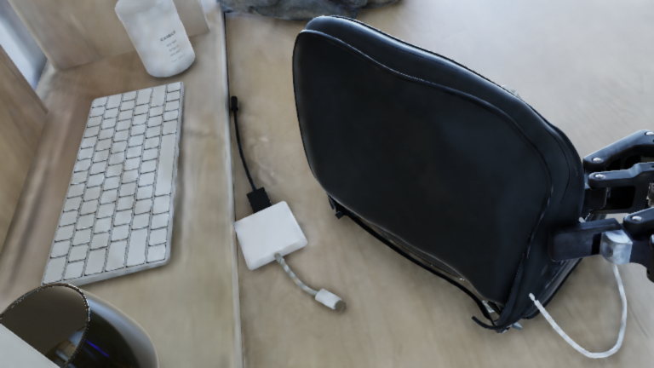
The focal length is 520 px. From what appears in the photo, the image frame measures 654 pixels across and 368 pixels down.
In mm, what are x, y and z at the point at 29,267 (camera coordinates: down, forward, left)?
(78, 490, 281)

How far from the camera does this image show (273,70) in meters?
0.670

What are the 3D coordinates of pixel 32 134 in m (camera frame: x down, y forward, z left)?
(-0.059, 0.619, 0.350)

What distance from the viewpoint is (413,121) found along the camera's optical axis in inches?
12.59

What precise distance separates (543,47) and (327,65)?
0.355 meters

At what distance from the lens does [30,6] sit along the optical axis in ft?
2.187

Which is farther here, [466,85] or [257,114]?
[257,114]

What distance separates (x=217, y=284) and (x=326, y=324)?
98 millimetres

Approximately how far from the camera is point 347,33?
351 millimetres

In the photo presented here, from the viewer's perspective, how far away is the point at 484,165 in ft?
0.987

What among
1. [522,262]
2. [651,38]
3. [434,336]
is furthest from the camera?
[651,38]

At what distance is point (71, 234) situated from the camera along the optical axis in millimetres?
493

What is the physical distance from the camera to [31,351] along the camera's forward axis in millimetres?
171

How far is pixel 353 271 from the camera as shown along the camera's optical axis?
443 millimetres

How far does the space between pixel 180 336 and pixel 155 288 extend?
0.057 meters

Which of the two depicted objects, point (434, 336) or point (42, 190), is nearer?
point (434, 336)

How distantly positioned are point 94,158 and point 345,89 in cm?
34.1
